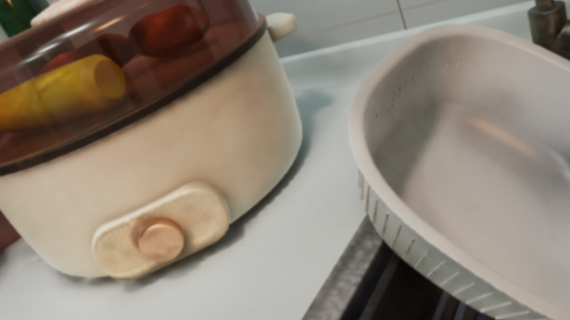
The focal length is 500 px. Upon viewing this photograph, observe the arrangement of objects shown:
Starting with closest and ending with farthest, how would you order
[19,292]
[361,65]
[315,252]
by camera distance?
1. [315,252]
2. [19,292]
3. [361,65]

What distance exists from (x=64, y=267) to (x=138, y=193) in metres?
0.14

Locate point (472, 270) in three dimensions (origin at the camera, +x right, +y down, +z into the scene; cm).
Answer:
(9.7, 5.7, 26.0)

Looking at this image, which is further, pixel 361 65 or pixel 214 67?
pixel 361 65

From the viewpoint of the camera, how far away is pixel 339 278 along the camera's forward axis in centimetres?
35.9

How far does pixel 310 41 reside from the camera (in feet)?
2.44

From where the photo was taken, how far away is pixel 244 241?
45.5 cm

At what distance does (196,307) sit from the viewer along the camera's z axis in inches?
15.66

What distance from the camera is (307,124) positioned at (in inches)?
25.13

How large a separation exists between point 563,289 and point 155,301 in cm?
32.0

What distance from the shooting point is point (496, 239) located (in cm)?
38.8

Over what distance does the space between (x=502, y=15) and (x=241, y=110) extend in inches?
13.01

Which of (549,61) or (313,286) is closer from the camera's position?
(313,286)

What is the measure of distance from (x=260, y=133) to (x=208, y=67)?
8.4 centimetres

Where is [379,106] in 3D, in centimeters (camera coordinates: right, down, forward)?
(6.9, -3.9, 37.1)

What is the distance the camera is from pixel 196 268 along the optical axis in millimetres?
447

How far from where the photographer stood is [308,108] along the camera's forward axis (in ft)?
2.25

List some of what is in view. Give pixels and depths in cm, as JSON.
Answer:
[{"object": "cream electric steamer", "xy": [195, 160], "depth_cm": 43.2}, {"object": "steamer dome lid", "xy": [26, 73], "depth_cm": 37.8}, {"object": "white colander", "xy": [492, 190], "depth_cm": 42.4}]
